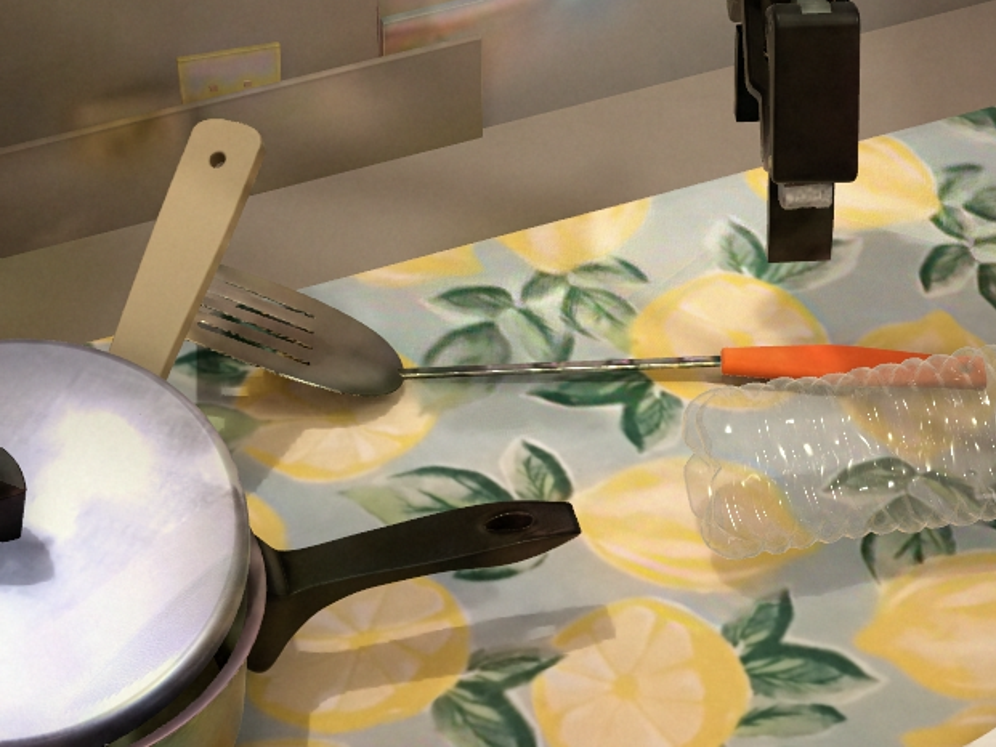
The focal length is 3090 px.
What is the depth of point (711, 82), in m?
2.606
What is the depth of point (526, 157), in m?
2.517
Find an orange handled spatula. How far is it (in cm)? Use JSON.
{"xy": [363, 361], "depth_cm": 116.1}
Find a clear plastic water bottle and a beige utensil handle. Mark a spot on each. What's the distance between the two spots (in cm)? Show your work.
Clear plastic water bottle: at (756, 473), depth: about 105.4 cm
Beige utensil handle: at (157, 327), depth: about 105.9 cm
Gap across the image: about 21.1 cm
Depth gap = 105.9 - 105.4 = 0.5 cm
Distance = sqrt(gap across the image^2 + depth gap^2) = sqrt(21.1^2 + 0.5^2) = 21.1 cm
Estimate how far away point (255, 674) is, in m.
1.047
